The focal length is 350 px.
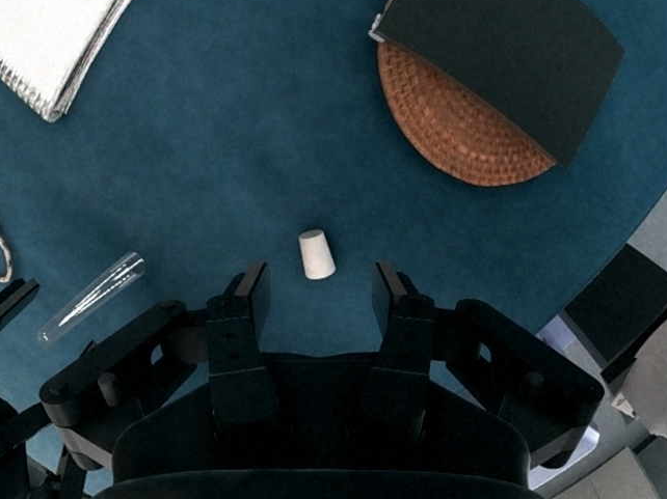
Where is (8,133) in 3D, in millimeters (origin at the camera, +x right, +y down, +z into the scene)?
(-265, -91, 182)

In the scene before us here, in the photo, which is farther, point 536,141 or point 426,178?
point 426,178

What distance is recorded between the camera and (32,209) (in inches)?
8.36

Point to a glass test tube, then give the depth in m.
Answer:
[98,288], 0.223 m

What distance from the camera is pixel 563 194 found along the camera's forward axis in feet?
0.708

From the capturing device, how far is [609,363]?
0.311 m

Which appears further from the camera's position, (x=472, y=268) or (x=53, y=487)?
(x=472, y=268)

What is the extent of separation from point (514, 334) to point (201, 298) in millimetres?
222

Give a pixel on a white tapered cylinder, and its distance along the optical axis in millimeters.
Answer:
(316,241), 212 millimeters

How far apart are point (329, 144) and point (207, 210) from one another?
91 millimetres

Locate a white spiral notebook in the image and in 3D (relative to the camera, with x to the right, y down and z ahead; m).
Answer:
(50, 40), at (-0.191, -0.137, 0.146)

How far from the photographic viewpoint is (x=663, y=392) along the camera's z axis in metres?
0.239

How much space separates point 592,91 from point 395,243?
0.552ft

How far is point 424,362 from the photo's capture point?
0.071 metres

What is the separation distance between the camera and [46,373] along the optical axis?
0.304 meters

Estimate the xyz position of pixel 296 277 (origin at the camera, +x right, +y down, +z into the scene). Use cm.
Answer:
(-2.6, 2.0, 24.1)

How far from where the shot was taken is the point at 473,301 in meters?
0.106

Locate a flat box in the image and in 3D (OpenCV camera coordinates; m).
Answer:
(569, 68), at (0.141, -0.105, 0.152)

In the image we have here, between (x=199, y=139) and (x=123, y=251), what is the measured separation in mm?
110

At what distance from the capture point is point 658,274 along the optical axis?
30.7 cm

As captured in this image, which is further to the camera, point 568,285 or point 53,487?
point 568,285
